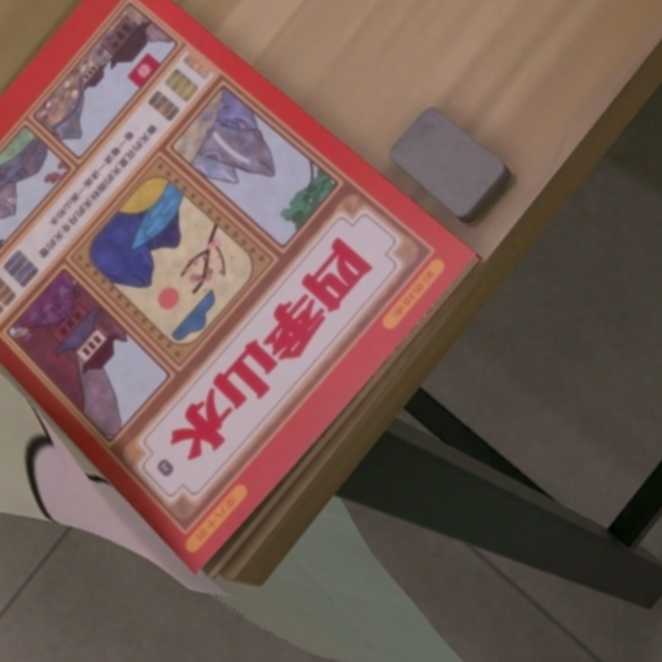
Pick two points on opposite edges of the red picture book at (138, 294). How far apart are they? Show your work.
True size ≈ 14.7 cm
Edge pixels: (43, 409), (297, 105)
Size in the image = √((297 - 43)² + (409 - 105)²) = 396 px
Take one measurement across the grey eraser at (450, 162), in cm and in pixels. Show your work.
True size ≈ 2.5 cm
Edge pixels: (426, 190), (473, 137)
Size in the image = √((473 - 426)² + (190 - 137)²) = 71 px
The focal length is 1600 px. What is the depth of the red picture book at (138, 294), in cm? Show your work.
Depth = focal length × true size / size in the image = 1600 × 14.7 / 396 = 59.4 cm
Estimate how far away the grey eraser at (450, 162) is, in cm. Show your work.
Depth = focal length × true size / size in the image = 1600 × 2.5 / 71 = 56.3 cm
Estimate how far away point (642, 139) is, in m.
1.35
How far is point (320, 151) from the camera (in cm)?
58.9
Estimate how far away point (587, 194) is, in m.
1.35
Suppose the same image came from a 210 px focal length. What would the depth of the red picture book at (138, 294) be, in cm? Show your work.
Depth = focal length × true size / size in the image = 210 × 14.7 / 396 = 7.8 cm
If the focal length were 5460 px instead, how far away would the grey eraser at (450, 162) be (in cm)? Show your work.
Depth = focal length × true size / size in the image = 5460 × 2.5 / 71 = 192.3 cm
